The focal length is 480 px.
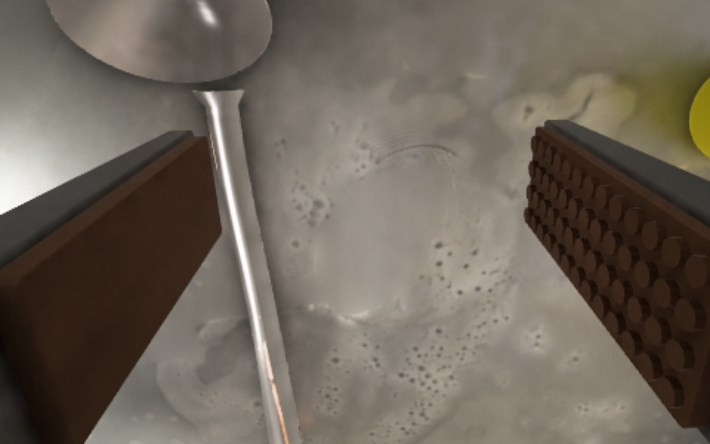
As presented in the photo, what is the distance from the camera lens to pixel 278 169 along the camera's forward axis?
26.2cm

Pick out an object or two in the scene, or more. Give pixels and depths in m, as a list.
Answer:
- metal ladle (184, 5): 0.230 m

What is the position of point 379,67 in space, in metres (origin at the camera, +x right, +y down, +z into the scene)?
(0.013, -0.078, 0.242)

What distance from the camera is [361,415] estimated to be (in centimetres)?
32.4

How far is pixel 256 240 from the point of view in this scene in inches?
10.40

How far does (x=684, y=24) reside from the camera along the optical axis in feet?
0.760

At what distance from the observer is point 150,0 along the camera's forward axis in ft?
0.743

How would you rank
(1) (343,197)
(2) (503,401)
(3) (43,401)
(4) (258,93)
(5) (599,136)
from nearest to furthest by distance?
(3) (43,401) < (5) (599,136) < (4) (258,93) < (1) (343,197) < (2) (503,401)

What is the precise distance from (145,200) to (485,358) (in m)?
0.280

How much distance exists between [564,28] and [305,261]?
7.28 inches

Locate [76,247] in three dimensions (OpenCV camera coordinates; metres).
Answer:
(-0.028, 0.003, 0.051)

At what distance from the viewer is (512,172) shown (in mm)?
261

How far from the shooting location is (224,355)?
1.008ft

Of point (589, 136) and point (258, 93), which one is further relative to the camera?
point (258, 93)

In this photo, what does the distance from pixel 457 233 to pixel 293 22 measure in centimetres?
14.2

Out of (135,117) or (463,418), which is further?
(463,418)

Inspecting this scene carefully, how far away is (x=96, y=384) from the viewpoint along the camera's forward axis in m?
0.055

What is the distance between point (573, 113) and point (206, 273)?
0.729ft
